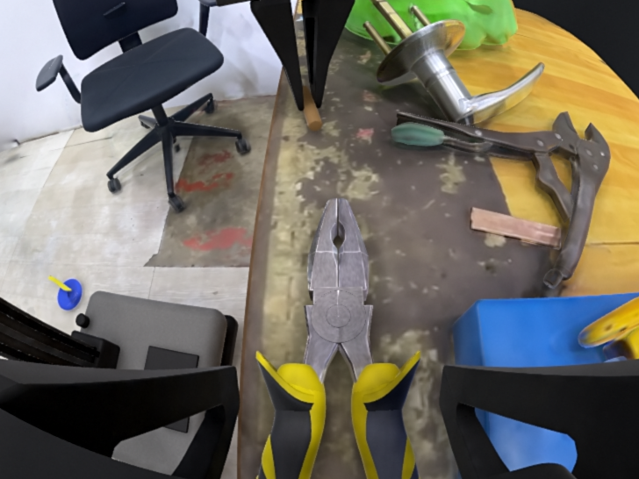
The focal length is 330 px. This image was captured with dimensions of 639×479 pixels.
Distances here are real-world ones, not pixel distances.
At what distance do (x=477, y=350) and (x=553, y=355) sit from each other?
3.1 cm

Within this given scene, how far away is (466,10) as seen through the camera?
0.194m

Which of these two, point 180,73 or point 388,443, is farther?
point 180,73

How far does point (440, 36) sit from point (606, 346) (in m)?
0.183

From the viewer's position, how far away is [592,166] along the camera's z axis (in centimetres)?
16.1

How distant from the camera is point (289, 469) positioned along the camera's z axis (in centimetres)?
8.9

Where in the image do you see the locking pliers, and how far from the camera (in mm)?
(501, 144), 168 mm

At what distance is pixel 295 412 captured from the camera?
0.100 metres

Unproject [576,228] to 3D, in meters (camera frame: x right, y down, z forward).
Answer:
(0.135, -0.005, 0.136)

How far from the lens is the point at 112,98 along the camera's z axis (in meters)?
0.802

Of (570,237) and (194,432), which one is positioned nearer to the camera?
(570,237)

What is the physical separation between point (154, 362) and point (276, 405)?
2.562ft

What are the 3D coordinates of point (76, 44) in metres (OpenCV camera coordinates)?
(-0.900, -0.708, 0.822)

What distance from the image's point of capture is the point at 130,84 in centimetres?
83.0

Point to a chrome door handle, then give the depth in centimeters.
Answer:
(434, 67), 17.5 centimeters

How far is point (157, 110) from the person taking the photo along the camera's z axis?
113.5cm

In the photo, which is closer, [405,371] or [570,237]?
[405,371]

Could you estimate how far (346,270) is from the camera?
12.8 centimetres

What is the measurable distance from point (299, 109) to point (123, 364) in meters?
0.842
